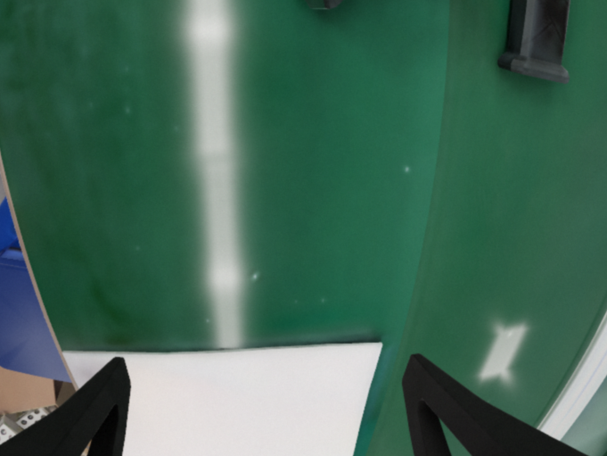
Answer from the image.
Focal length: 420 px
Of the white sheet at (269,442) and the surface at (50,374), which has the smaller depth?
white sheet at (269,442)
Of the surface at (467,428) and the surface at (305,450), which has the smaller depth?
surface at (467,428)
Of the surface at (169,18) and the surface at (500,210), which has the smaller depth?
surface at (169,18)
